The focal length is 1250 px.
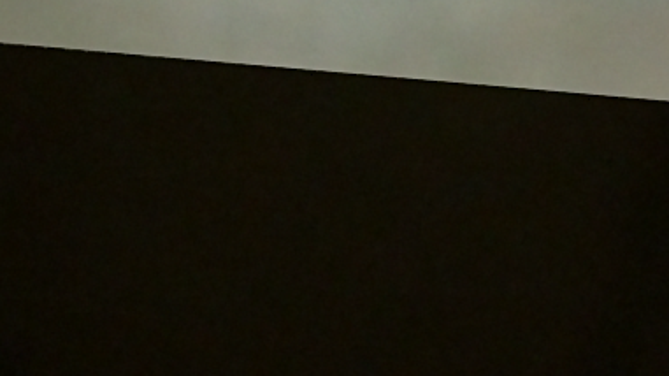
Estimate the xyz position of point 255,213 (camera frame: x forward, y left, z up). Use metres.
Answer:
(1.107, 0.070, -0.022)

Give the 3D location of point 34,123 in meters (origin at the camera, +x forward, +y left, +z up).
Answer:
(1.059, 0.253, 0.054)

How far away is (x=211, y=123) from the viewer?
1034mm

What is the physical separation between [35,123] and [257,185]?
0.193 m

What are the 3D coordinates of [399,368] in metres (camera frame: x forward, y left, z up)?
(1.248, -0.065, -0.179)

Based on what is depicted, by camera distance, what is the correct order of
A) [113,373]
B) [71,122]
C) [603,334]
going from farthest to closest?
[113,373], [603,334], [71,122]

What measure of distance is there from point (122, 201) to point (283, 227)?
14.5 cm

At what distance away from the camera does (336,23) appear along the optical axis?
3.089ft

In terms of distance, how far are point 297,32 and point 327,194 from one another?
0.585 ft

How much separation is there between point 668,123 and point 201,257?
0.444m

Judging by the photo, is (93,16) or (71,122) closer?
(93,16)

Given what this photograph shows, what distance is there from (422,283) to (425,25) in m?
0.303

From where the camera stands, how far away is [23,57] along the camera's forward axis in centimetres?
100.5

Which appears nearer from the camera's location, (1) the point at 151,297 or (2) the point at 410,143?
(2) the point at 410,143

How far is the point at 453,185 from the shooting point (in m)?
1.051

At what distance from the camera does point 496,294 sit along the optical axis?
1148 millimetres

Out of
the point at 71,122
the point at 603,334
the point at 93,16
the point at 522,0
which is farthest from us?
the point at 603,334

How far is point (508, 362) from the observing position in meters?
1.221

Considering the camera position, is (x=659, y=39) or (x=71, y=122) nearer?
(x=659, y=39)

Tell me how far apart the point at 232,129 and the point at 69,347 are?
0.379m

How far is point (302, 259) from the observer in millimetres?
1145

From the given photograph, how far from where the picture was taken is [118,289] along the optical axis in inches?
47.62

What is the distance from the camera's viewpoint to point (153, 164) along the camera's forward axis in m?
1.078
